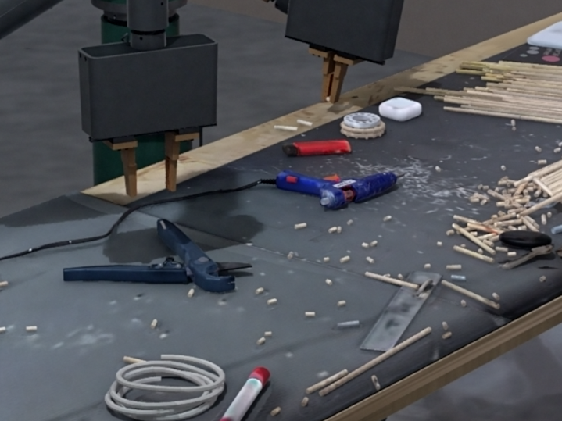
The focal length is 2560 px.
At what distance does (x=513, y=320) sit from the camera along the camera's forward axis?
101.76 inches

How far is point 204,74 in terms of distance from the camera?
2.64 m

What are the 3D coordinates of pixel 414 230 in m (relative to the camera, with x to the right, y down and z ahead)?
(0.148, 0.022, 2.835)

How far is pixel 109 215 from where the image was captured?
9.447 ft

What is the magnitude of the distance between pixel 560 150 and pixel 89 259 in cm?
65.6

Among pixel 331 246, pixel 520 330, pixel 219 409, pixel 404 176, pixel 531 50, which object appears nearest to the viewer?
pixel 219 409

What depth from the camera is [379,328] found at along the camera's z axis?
2.56 metres

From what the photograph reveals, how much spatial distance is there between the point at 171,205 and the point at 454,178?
0.34 m

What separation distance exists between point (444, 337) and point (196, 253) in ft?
1.05

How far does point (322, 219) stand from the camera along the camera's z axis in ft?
9.40

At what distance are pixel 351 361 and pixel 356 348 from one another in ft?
0.10

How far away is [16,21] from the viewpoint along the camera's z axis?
2634 mm

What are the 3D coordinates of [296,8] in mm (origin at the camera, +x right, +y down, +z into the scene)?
(20, -253, 3206)

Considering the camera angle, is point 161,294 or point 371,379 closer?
point 371,379

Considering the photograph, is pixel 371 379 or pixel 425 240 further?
pixel 425 240

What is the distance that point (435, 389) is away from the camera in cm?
262.5

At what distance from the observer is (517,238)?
2774 millimetres
